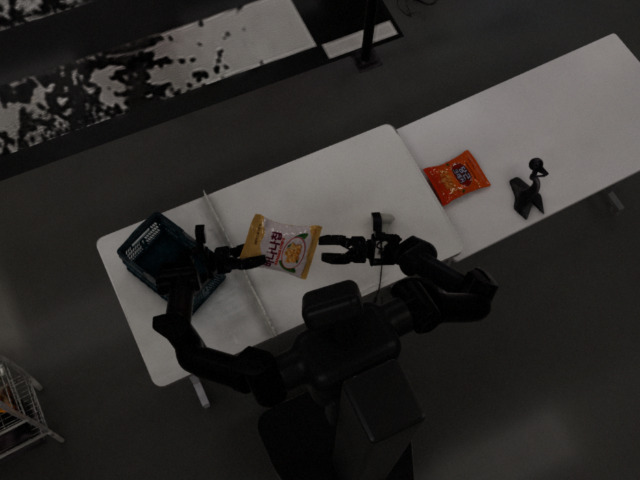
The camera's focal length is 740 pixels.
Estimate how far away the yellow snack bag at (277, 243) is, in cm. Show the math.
Actual size ≈ 22.7 cm
Edge pixels: (247, 236), (314, 253)
Apparent size = √((314 − 247)² + (253 − 236)²) = 69 px
Distance from the camera = focal length × actual size ÷ apparent size = 740 × 22.7 ÷ 69 = 243.4 cm
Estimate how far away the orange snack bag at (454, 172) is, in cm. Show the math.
Actual size ≈ 14.7 cm
Edge pixels: (449, 160), (464, 194)
Apparent size = √((464 − 449)² + (194 − 160)²) = 37 px
Distance from the camera = focal length × actual size ÷ apparent size = 740 × 14.7 ÷ 37 = 294.0 cm
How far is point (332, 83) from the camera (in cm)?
384.9
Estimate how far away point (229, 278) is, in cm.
262.5
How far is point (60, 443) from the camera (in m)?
3.111
